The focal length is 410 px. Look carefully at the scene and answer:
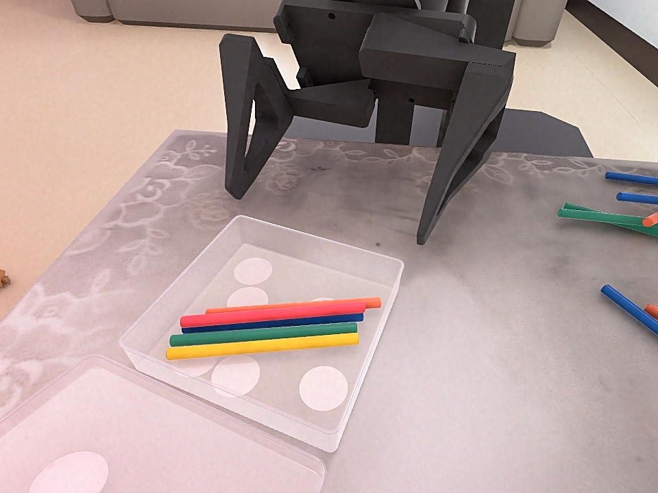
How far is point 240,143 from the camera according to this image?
21.5 centimetres

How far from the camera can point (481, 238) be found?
0.220m

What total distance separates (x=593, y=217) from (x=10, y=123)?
1.641 m

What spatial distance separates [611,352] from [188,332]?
6.88 inches

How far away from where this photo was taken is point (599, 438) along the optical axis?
0.141 m

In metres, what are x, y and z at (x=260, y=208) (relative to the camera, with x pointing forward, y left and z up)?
(0.241, 0.039, 0.022)

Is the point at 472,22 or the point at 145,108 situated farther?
the point at 145,108

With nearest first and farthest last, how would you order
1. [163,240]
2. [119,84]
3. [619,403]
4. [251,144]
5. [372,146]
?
1. [619,403]
2. [163,240]
3. [251,144]
4. [372,146]
5. [119,84]

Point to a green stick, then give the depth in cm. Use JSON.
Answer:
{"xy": [595, 218], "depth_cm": 22.0}

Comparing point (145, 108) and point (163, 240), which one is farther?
point (145, 108)

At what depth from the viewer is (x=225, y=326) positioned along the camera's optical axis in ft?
0.561

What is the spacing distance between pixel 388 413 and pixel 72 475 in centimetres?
9.9

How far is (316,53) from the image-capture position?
239 millimetres

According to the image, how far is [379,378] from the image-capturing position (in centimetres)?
16.0

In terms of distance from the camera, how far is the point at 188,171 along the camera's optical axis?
0.886 ft

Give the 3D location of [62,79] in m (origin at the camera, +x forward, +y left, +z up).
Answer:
(1.614, 1.012, 0.638)

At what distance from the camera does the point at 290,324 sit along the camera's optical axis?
0.173 metres

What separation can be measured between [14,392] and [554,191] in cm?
28.9
